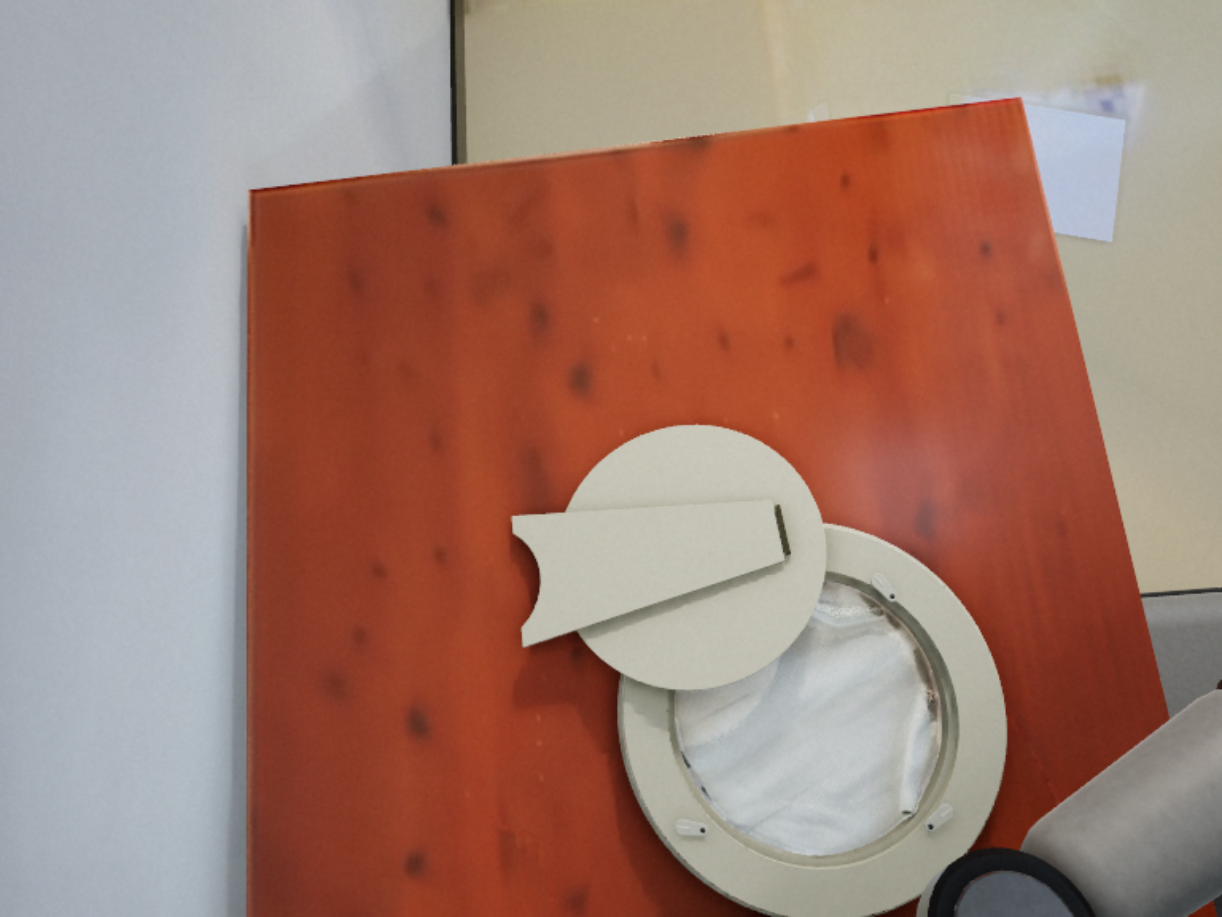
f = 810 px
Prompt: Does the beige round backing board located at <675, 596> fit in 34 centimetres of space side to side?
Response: Yes.

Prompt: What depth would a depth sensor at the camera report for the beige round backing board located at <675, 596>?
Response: 50.5 centimetres.

